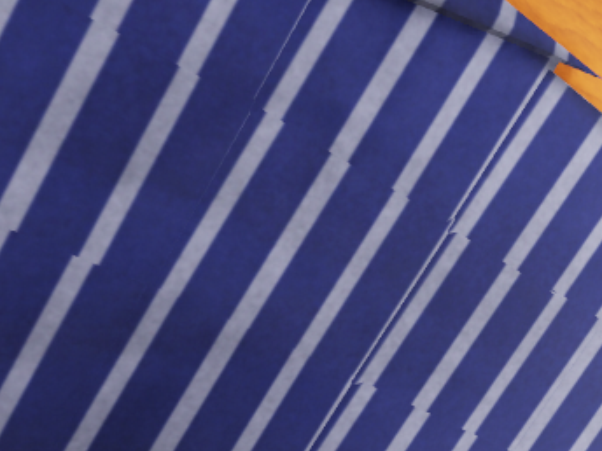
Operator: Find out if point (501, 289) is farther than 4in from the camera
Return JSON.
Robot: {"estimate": true}
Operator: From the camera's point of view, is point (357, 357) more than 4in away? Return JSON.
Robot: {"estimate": true}
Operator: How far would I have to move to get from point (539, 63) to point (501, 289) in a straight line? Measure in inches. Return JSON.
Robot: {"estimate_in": 3.2}
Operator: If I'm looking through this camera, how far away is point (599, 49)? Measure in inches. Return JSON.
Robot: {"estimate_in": 7.6}
